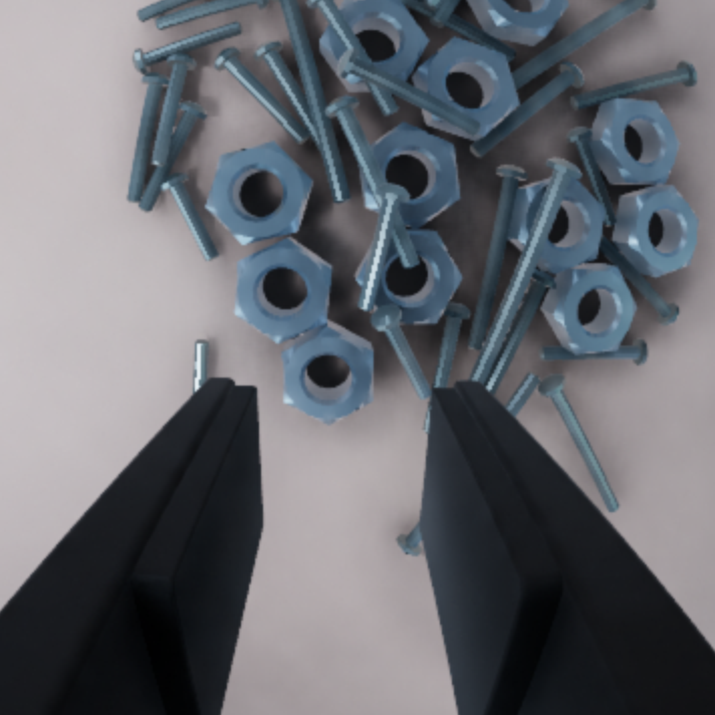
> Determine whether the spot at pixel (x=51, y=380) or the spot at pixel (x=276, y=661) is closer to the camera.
the spot at pixel (x=51, y=380)
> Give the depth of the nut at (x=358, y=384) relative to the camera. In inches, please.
4.1 in
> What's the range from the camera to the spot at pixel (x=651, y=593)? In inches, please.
1.1 in
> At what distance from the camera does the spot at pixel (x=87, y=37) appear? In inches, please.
3.6 in
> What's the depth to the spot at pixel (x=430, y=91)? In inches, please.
3.5 in
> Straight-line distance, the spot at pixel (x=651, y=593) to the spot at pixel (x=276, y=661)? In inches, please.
5.4 in
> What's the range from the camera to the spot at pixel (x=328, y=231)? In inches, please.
4.2 in
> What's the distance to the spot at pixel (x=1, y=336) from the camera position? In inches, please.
4.2 in
